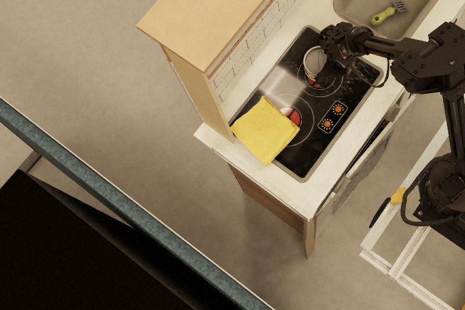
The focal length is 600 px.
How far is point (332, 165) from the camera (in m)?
1.14
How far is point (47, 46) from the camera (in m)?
2.03
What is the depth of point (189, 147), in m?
1.88
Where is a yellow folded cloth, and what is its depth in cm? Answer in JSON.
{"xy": [262, 124], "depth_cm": 115.9}
